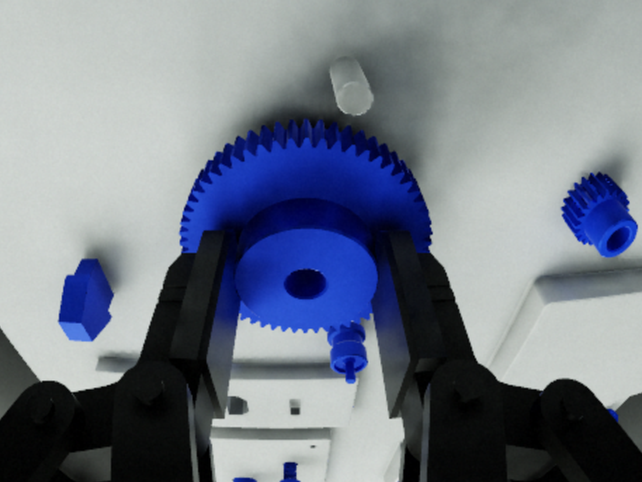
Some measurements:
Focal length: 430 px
Q: Quick one: pixel x=547, y=42 or the blue block at x=92, y=315, which is farther out from the camera? Format: JSON
A: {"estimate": "blue block at x=92, y=315"}
Q: depth from camera for pixel x=96, y=333
In centimetres, please. Format: JSON
A: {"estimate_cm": 12.6}
Q: How far does pixel x=420, y=315 lie from the point of view of this shot (centimetres)? Format: JSON
A: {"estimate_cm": 7.5}
Q: From the camera's point of view, which is nearer: pixel x=412, y=387 or pixel x=499, y=173? Format: JSON
A: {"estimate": "pixel x=412, y=387"}
Q: what is distance of pixel x=304, y=31 to the camera
In centimetres, please. Format: JSON
A: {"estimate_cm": 9.1}
Q: What's the as-the-crow-flies distance from pixel x=304, y=31 to pixel x=7, y=30 (centimetres)? Format: JSON
A: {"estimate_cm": 7.9}
Q: Along the viewing direction, how far away is pixel x=7, y=30 (centimetres)? Format: JSON
A: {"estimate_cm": 8.0}
